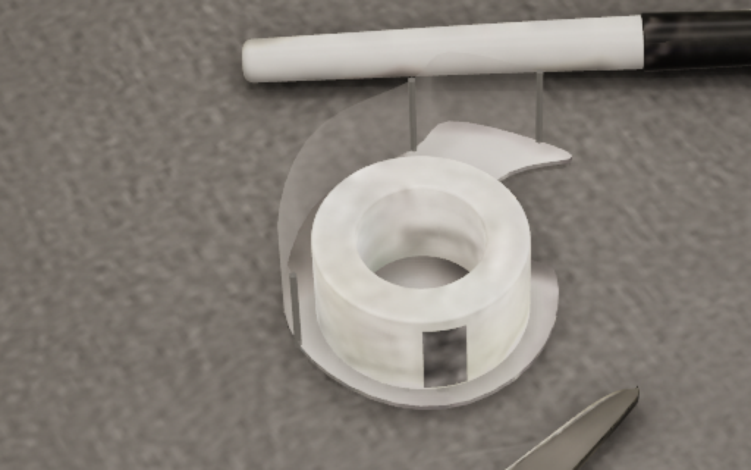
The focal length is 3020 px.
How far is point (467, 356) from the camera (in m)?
0.583
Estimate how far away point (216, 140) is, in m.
0.638
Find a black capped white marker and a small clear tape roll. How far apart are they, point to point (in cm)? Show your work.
Black capped white marker: at (597, 53), depth ~ 63.9 cm
Small clear tape roll: at (436, 241), depth ~ 60.8 cm
Offset across the image ~ 5.3 cm
Depth offset = 63.9 - 60.8 = 3.1 cm
Straight-line distance = sqrt(offset across the image**2 + depth offset**2) = sqrt(5.3**2 + 3.1**2) = 6.1 cm
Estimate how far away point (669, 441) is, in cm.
58.2
